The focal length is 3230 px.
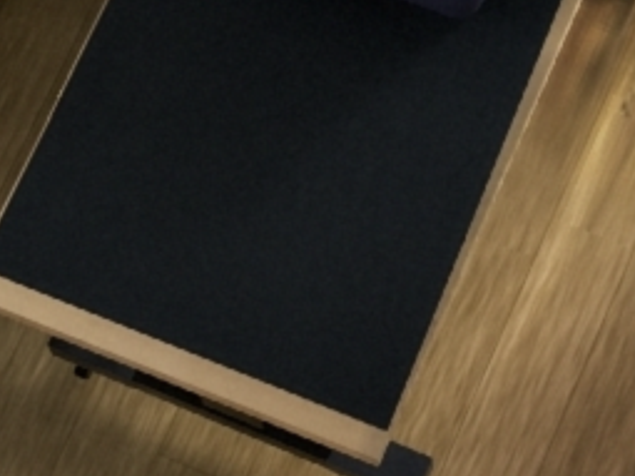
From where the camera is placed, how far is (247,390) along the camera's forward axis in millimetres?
4228

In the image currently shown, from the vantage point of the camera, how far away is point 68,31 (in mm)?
5256

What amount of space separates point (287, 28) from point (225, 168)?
0.724 ft

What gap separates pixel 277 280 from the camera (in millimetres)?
4278

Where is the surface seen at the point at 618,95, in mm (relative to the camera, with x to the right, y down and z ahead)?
(481, -227, 5177)

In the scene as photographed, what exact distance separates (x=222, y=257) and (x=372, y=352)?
0.24 metres

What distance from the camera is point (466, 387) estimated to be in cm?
502.0

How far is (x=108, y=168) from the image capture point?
4343 mm

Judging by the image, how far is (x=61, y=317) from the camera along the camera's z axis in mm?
4271

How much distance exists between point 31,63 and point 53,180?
93.1 centimetres

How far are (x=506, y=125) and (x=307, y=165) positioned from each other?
273 mm

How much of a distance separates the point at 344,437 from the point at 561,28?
2.128ft

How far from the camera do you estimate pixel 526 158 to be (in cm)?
514.7

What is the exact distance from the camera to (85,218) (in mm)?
4318

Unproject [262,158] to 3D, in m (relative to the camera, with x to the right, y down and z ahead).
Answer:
(-0.074, -0.107, 4.341)

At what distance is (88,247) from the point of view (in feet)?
14.12

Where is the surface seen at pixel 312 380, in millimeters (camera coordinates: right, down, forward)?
(-7, 185, 4227)

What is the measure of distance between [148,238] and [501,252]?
94.2cm
